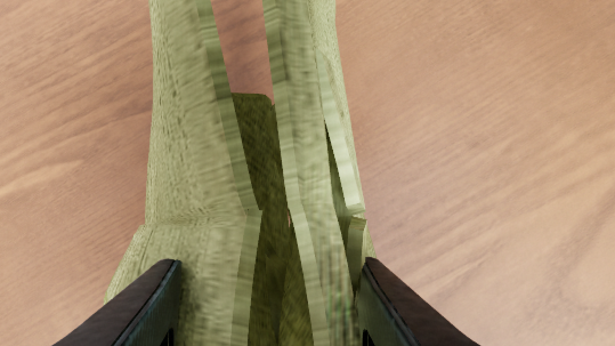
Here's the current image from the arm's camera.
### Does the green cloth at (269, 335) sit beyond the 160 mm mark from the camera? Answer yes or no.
No

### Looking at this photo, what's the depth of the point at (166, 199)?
About 106 mm

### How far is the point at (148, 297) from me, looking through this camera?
About 76 mm

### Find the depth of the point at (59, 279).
About 255 mm

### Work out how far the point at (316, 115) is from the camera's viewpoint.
About 85 mm

